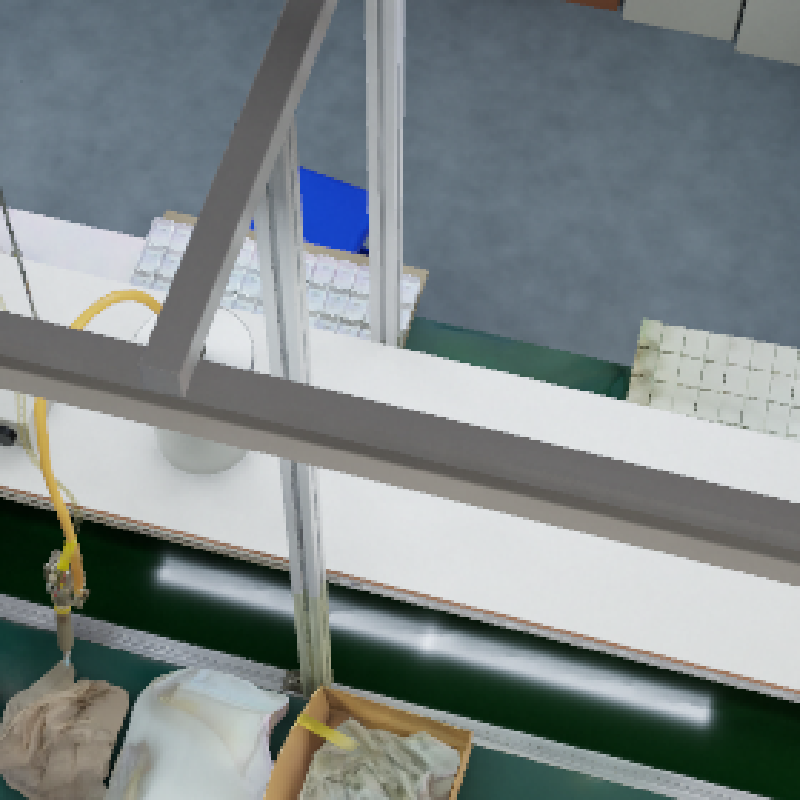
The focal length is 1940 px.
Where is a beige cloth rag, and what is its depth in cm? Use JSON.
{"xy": [75, 727], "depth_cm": 312.0}
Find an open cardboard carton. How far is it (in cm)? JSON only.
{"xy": [284, 775], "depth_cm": 305.0}
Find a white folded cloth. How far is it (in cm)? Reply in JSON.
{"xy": [215, 795], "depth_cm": 304.9}
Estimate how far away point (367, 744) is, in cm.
307.9
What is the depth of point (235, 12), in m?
4.876
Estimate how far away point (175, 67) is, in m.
4.798
